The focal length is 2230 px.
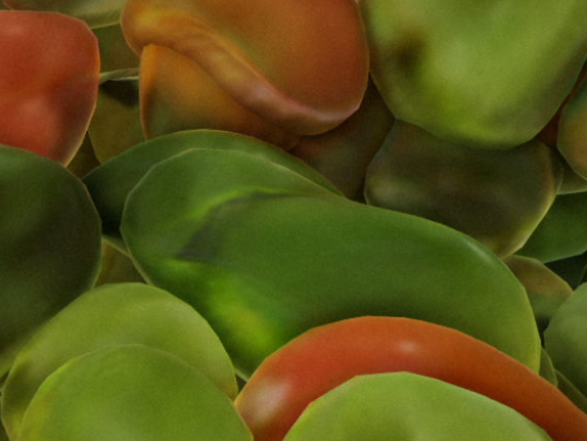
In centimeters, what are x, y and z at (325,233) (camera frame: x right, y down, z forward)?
(0.5, 0.2, 32.6)

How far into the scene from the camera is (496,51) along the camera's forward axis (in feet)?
1.162

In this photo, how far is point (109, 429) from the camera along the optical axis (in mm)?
267

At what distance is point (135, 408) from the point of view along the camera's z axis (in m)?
0.270

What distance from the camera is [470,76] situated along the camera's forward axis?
1.167ft

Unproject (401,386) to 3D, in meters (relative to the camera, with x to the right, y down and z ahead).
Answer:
(0.013, 0.020, 0.273)

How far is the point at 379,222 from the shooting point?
328 mm

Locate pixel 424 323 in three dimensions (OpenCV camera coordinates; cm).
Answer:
(1.8, 1.4, 30.0)

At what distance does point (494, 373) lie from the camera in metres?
0.292

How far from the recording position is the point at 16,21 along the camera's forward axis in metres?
0.395

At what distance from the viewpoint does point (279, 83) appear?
36.2 cm

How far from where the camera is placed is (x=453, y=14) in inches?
14.10
